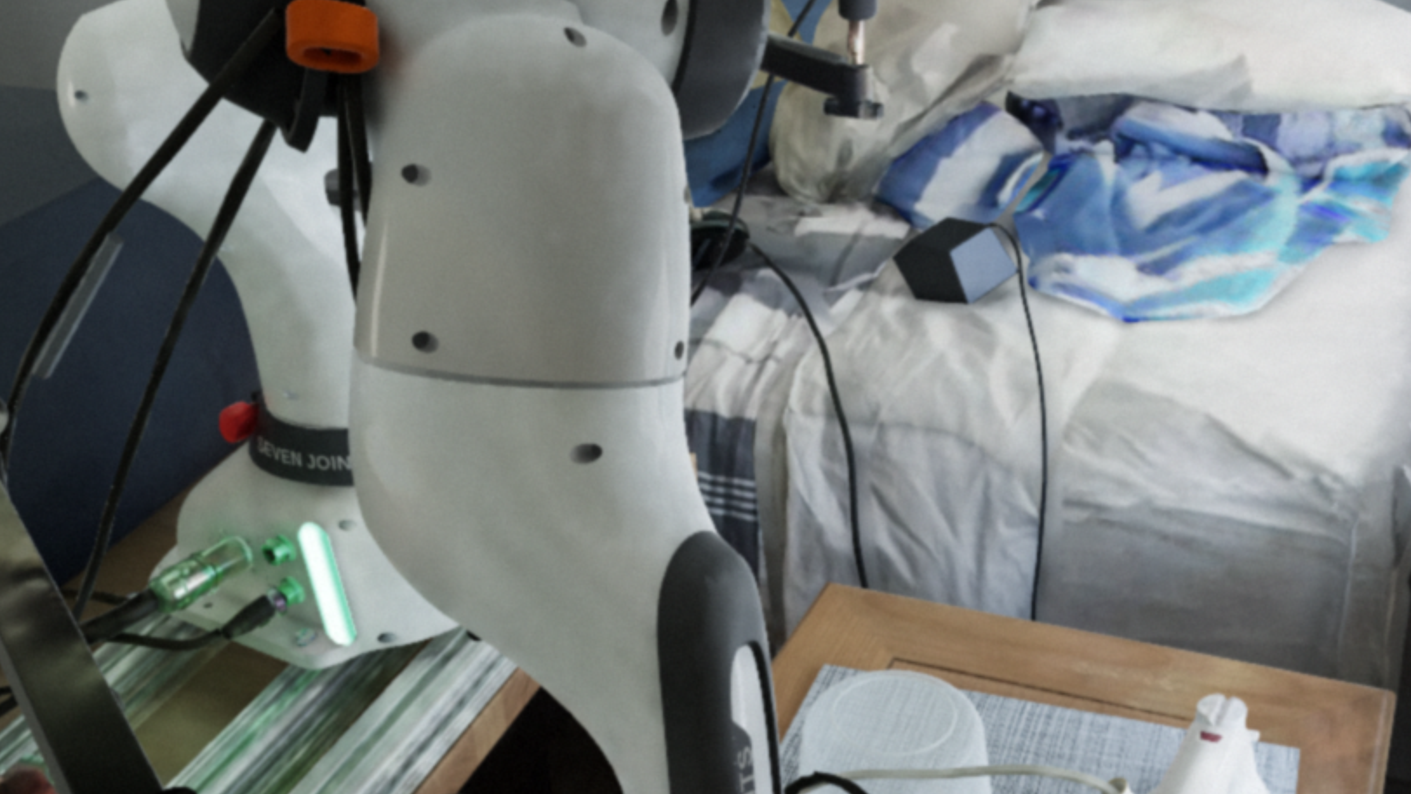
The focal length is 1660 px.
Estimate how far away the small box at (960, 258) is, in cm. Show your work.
Actual size ≈ 10.1 cm
Endpoints: (911, 290), (996, 236)
Apparent size = √((996 - 911)² + (290 - 236)²) = 101 px
Depth = focal length · actual size / apparent size = 1660 · 10.1 / 101 = 166.0 cm
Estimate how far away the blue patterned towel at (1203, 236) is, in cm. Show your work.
Actual size ≈ 39.3 cm
Endpoints: (1019, 238), (1386, 236)
Apparent size = √((1386 - 1019)² + (238 - 236)²) = 367 px
Depth = focal length · actual size / apparent size = 1660 · 39.3 / 367 = 177.8 cm
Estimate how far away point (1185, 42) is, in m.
1.754
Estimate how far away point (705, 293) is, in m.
1.713
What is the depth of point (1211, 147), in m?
1.988
